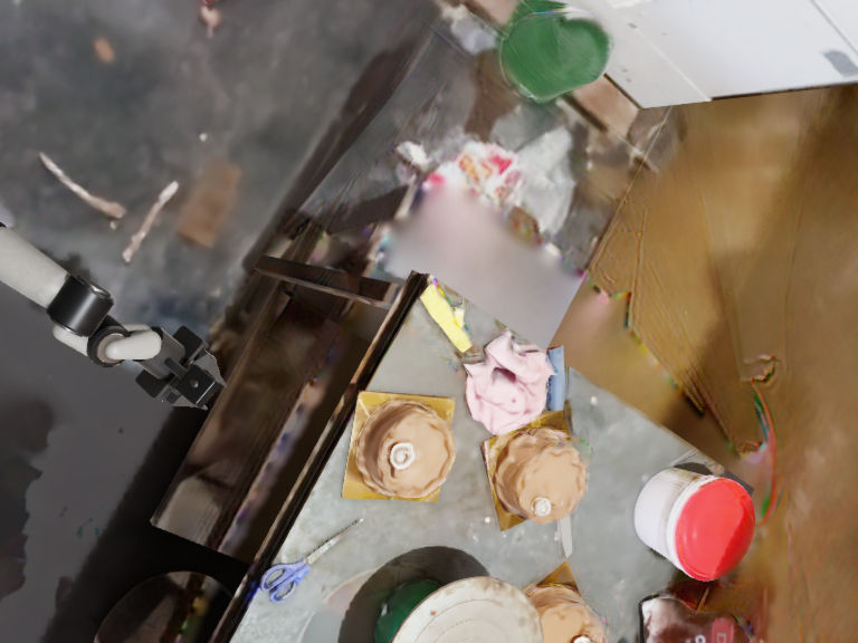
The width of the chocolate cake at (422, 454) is 16 cm.
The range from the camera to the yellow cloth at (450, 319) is 143 cm.
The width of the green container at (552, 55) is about 28 cm.
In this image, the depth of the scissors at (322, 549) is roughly 139 cm.
